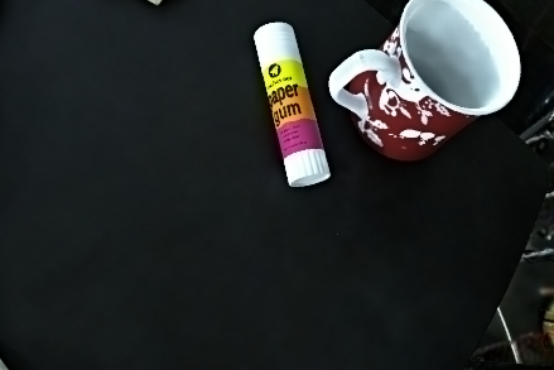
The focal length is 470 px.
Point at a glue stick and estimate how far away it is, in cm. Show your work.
Position in the image: (283, 85)
Edge pixels: (280, 60), (311, 184)
Size in the image = sqrt((311 - 280)^2 + (184 - 60)^2) = 128 px
Actual size: about 9.0 cm
Depth = focal length * actual size / size in the image = 470 * 9.0 / 128 = 33.0 cm
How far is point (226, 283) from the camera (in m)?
0.31
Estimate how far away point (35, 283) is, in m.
0.28
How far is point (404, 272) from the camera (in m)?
0.36
